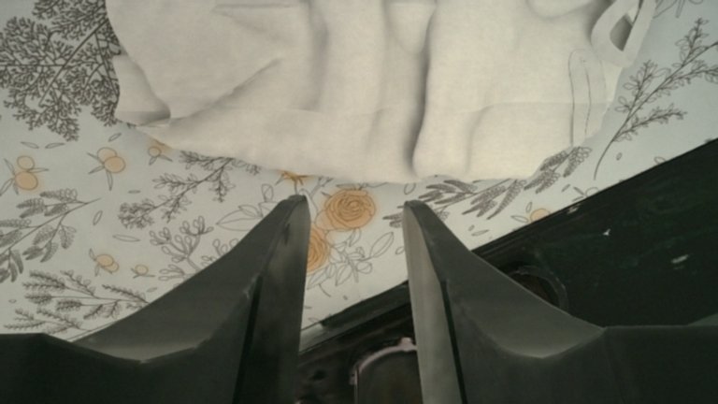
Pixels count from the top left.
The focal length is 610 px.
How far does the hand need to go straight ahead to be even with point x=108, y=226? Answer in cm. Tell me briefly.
Looks like 9.1 centimetres.

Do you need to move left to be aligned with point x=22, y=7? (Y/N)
Y

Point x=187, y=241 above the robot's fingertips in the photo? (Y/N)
N.

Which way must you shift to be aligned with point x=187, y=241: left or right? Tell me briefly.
From what I can see, left.

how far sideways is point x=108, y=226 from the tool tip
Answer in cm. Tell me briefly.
Best guess: 13.4 centimetres to the left.

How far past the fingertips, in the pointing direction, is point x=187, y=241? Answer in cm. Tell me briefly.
8.7 centimetres along the approach axis.

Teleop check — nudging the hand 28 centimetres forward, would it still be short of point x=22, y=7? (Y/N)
N

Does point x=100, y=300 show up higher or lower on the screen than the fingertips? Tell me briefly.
Point x=100, y=300 is lower in the photo.

